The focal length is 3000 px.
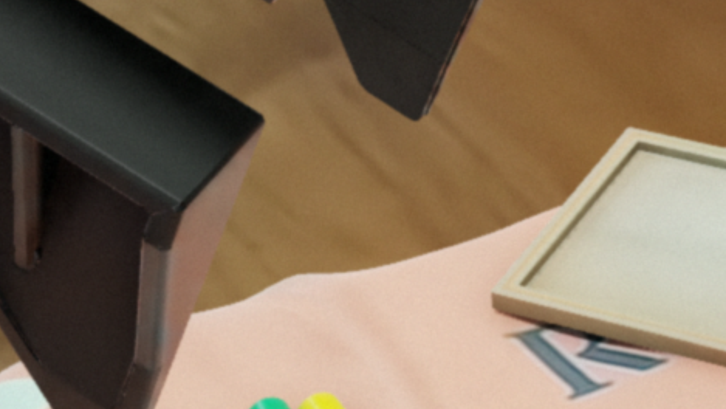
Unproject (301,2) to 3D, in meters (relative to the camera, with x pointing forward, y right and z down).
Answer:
(2.054, -0.042, -0.138)

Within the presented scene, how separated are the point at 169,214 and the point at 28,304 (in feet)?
0.200

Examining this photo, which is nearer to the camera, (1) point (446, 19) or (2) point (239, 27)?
(1) point (446, 19)

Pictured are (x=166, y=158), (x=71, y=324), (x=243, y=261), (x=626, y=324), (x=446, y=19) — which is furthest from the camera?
(x=243, y=261)

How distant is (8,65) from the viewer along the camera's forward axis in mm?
369

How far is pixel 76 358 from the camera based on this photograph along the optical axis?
421 millimetres

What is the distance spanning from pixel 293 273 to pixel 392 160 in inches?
5.30

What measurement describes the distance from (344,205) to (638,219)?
33.37 inches

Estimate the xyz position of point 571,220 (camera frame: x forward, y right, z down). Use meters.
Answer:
(0.989, 0.069, 0.005)

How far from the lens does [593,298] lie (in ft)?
3.145

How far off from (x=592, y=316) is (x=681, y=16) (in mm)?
1086

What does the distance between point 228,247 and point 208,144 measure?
4.709ft

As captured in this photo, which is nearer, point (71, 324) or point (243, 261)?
point (71, 324)

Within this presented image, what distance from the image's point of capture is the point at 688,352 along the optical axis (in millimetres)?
932

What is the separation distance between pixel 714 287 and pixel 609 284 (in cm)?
3.4

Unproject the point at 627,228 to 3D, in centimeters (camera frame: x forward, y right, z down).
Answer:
(99.0, 8.7, 0.8)

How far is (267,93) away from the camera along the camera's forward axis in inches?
76.89

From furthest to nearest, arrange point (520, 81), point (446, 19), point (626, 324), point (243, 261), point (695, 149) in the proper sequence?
point (520, 81)
point (243, 261)
point (695, 149)
point (626, 324)
point (446, 19)

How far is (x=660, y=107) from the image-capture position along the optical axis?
1911 millimetres

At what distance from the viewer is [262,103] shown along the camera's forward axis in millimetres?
1943

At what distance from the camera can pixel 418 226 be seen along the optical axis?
1.810 metres

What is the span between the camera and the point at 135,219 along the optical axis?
1.296 ft

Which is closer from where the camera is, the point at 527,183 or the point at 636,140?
the point at 636,140
